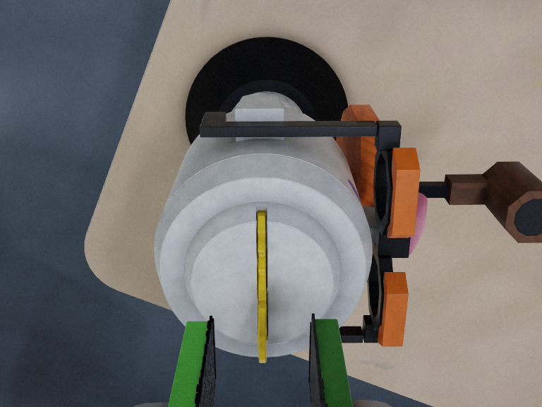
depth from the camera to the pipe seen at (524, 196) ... 246 mm
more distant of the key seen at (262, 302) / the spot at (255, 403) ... The spot at (255, 403)
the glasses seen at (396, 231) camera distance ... 209 mm
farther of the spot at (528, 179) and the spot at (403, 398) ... The spot at (403, 398)
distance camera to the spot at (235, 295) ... 204 mm
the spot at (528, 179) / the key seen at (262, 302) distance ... 134 mm
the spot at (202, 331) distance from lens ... 163 mm
